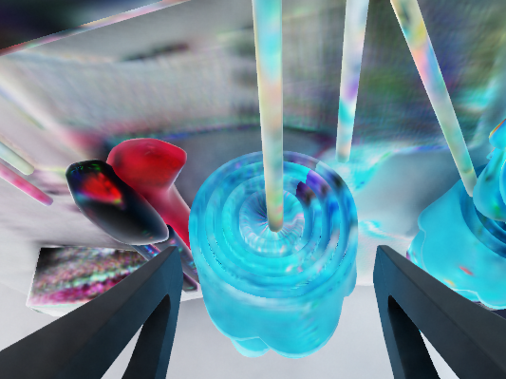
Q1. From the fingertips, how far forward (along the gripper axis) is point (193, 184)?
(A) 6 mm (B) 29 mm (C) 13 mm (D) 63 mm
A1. B

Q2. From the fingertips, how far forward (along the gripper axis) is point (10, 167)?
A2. 12 mm

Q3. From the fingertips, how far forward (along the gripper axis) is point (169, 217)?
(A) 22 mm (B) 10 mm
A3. A

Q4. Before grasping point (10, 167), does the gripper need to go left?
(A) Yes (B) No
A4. A

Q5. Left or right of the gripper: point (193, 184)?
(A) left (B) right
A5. A

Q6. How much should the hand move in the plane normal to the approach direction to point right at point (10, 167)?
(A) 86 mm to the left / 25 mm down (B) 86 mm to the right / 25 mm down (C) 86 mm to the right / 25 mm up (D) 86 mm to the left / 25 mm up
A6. D

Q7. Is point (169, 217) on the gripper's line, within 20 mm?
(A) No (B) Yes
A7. A

